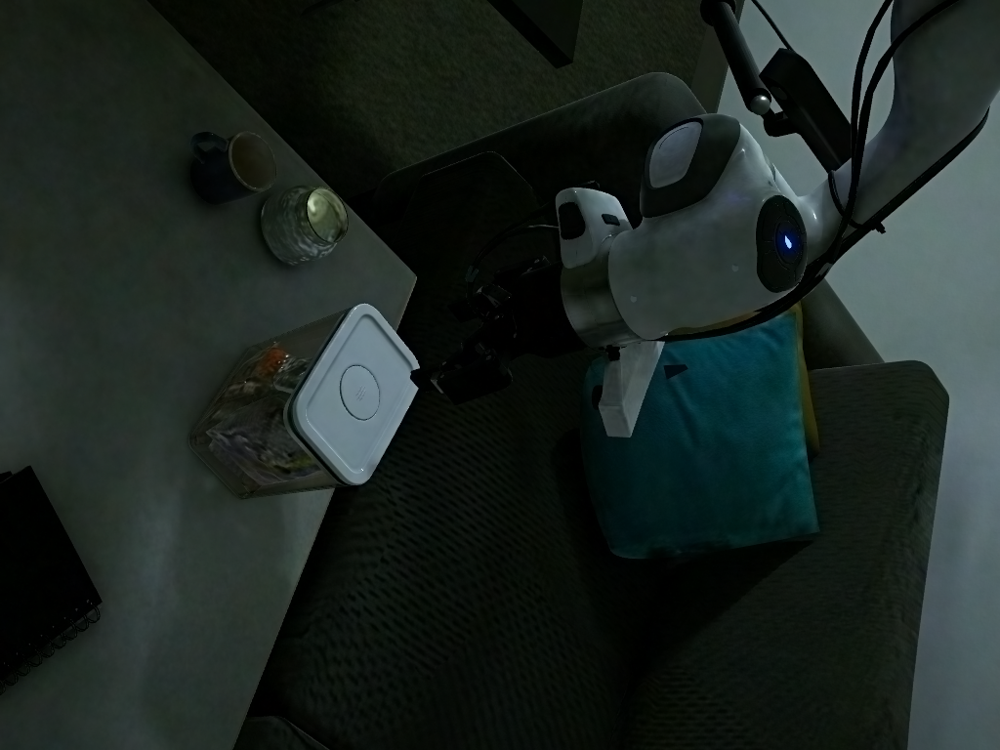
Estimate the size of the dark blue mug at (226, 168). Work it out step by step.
Actual size ≈ 8.4 cm
Edges: (190, 168), (277, 168)
Size in the image = 277 - 190 = 87 px
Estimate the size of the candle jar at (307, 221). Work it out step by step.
Actual size ≈ 9.1 cm
Edges: (263, 238), (345, 208)
Size in the image = √((345 - 263)² + (238 - 208)²) = 87 px
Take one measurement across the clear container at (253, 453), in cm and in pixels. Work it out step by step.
Actual size ≈ 15.5 cm
Edges: (268, 340), (269, 496)
Size in the image = √((269 - 268)² + (496 - 340)²) = 156 px
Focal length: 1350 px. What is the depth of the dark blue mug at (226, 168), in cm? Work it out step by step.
Distance = focal length · actual size / size in the image = 1350 · 8.4 / 87 = 130.3 cm
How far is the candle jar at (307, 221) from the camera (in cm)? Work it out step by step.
Distance = focal length · actual size / size in the image = 1350 · 9.1 / 87 = 141.2 cm
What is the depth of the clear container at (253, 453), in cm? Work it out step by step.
Distance = focal length · actual size / size in the image = 1350 · 15.5 / 156 = 134.1 cm
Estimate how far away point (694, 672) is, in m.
1.754
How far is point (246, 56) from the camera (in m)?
2.057
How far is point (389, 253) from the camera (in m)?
1.548
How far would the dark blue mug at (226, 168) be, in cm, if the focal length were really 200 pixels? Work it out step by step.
Distance = focal length · actual size / size in the image = 200 · 8.4 / 87 = 19.3 cm
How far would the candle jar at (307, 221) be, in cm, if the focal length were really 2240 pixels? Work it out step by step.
Distance = focal length · actual size / size in the image = 2240 · 9.1 / 87 = 234.3 cm
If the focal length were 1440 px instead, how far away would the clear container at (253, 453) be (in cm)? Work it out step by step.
Distance = focal length · actual size / size in the image = 1440 · 15.5 / 156 = 143.1 cm
